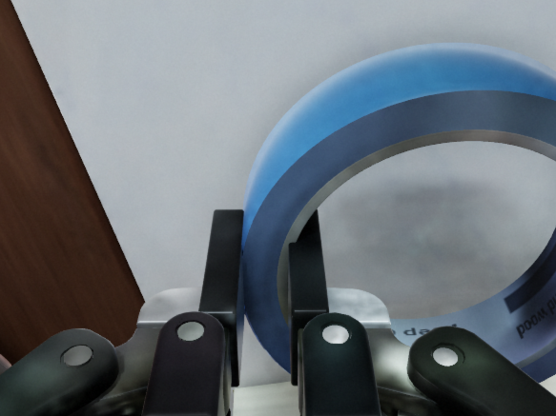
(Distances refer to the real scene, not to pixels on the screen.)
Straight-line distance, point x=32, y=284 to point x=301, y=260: 12 centimetres.
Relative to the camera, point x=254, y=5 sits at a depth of 16 centimetres.
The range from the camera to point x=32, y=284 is 21 centimetres.
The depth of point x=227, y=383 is 12 centimetres.
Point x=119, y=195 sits 19 centimetres from the camera.
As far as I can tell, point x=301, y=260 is 13 centimetres from the camera.
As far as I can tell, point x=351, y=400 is 10 centimetres from the camera.
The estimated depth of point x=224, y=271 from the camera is 13 centimetres.
